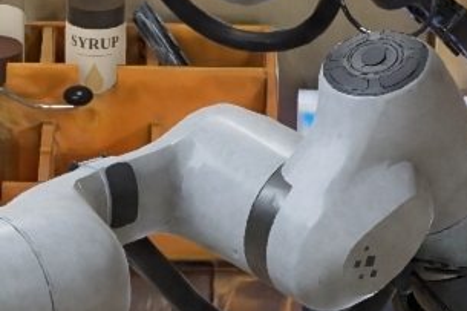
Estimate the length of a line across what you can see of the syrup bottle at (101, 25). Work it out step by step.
True span ≈ 5.9 cm
Opposite edges: (66, 25), (125, 25)
Apparent span = 125 − 66 = 59 px
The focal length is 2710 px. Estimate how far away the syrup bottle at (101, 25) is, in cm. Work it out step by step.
Distance from the camera = focal length × true span ÷ apparent span = 2710 × 5.9 ÷ 59 = 271.0 cm
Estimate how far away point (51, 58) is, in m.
2.75
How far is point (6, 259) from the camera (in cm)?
151.9
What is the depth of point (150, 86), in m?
2.75
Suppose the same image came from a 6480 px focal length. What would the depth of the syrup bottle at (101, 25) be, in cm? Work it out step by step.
Distance from the camera = focal length × true span ÷ apparent span = 6480 × 5.9 ÷ 59 = 648.0 cm
